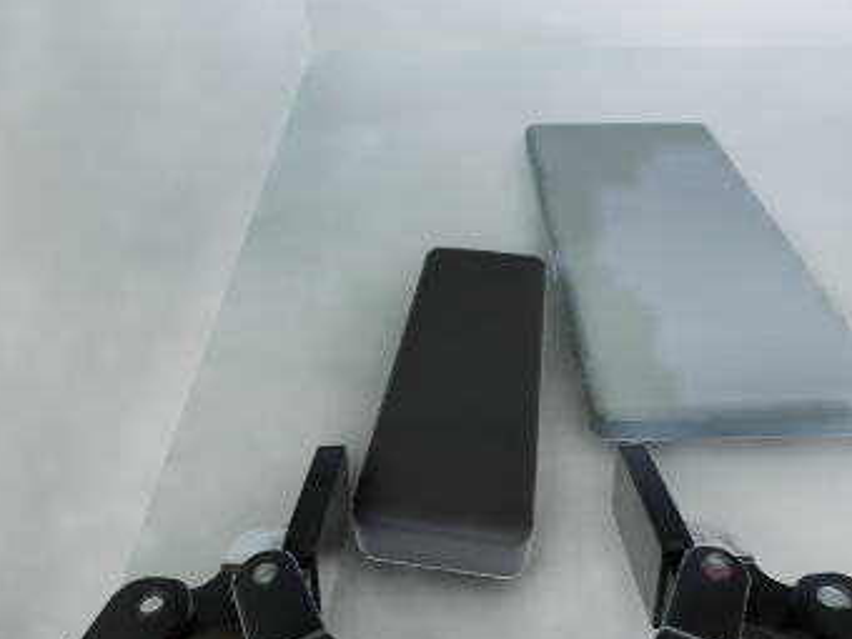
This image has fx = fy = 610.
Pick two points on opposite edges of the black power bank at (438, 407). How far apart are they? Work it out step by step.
True size ~ 4.4 cm
Edge pixels: (380, 401), (538, 418)
Size in pixels = sqrt((538 - 380)**2 + (418 - 401)**2) = 159 px
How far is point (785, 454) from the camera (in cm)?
18.8
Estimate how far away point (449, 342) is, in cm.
18.9
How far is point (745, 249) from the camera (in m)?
0.24
